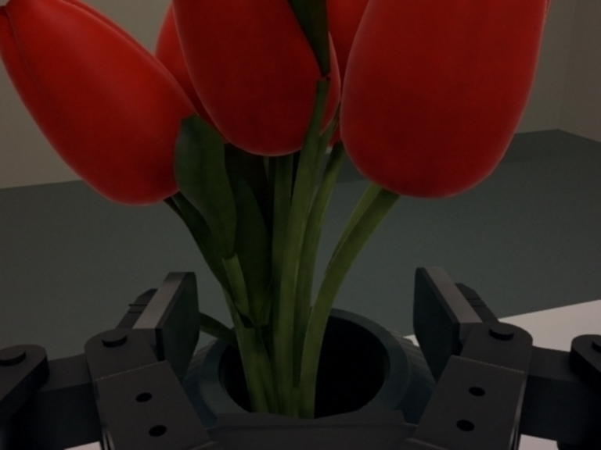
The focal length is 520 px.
The camera sees the red flowers at pixel [232, 114] at a depth of 11 cm.
Seen from the camera, the point at [273, 373] lies at a depth of 15 cm.
In terms of distance to the camera, between the point at [223, 87] and the point at [142, 301] the larger belongs to the point at [142, 301].
From the camera's viewpoint, the closer of the point at [444, 21] and the point at [296, 195] is the point at [444, 21].
From where the picture was taken, the point at [217, 237] is about 13 cm away.
From the viewpoint of this photo, the point at [348, 425] is 8 cm away.
